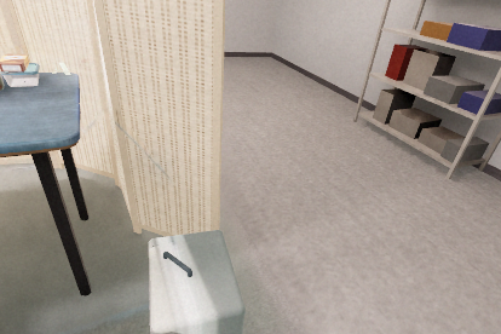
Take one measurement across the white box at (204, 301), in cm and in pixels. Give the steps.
Physical size ≈ 29.3 cm
Opposite edges: (150, 309), (241, 297)
Size in the image = √((241 − 150)² + (309 − 297)²) = 92 px
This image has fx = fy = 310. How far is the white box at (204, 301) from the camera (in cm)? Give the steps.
Distance from the camera = focal length × physical size / size in the image = 310 × 29.3 / 92 = 98.7 cm
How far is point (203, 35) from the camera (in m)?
1.024
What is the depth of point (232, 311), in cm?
100.5
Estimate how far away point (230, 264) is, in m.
1.166
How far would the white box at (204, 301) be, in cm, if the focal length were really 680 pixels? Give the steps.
Distance from the camera = focal length × physical size / size in the image = 680 × 29.3 / 92 = 216.6 cm
